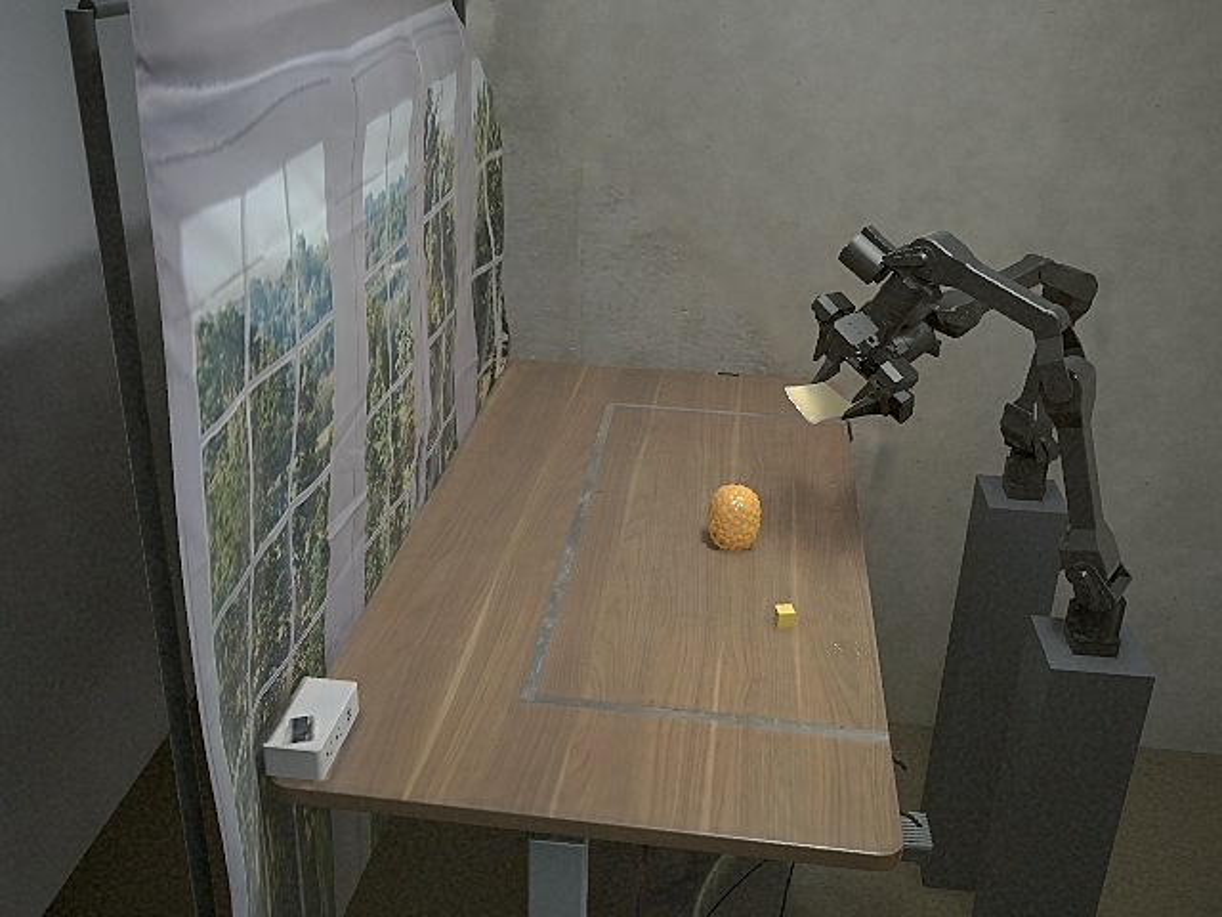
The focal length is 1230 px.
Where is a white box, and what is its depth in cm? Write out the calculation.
Location: (296, 740)
Edges: (281, 712), (341, 744)
Apparent size = √((341 - 281)² + (744 - 712)²) = 68 px
True size ≈ 8.1 cm
Distance from the camera = focal length × true size / apparent size = 1230 × 8.1 / 68 = 146.5 cm
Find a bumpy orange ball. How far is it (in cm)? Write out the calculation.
Location: (739, 522)
Edges: (734, 485), (734, 549)
Apparent size = 549 - 485 = 64 px
True size ≈ 10.3 cm
Distance from the camera = focal length × true size / apparent size = 1230 × 10.3 / 64 = 198.0 cm
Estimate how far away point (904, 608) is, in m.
2.89
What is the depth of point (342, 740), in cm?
149.8
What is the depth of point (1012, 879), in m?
1.85
